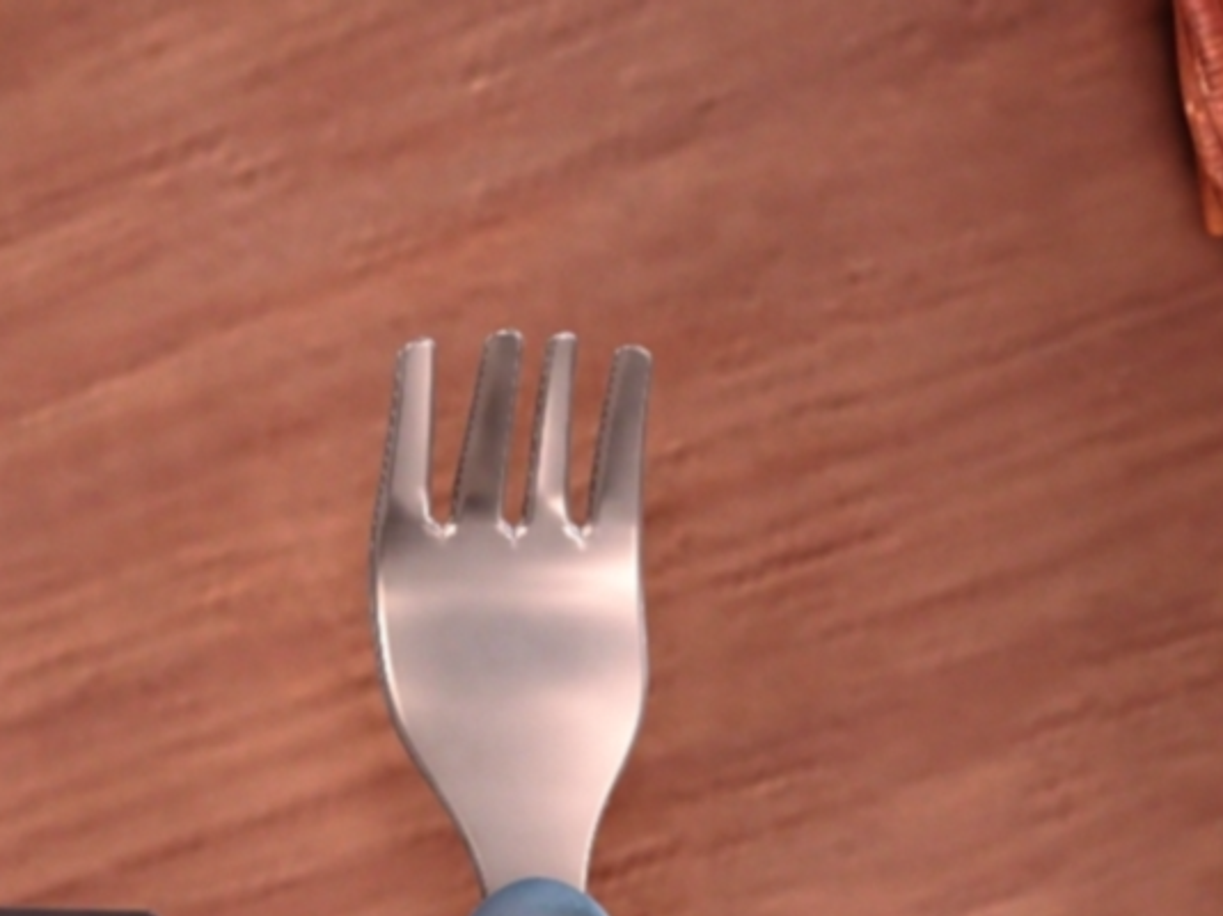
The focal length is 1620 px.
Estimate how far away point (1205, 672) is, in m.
0.198
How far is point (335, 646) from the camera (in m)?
0.201
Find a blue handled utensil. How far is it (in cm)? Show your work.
Position in the image: (555, 669)
Edge pixels: (376, 657), (648, 661)
Apparent size = sqrt((648 - 376)**2 + (661 - 657)**2) = 272 px
True size ~ 2.6 cm
Distance = focal length * true size / apparent size = 1620 * 2.6 / 272 = 15.5 cm
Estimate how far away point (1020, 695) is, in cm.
19.9
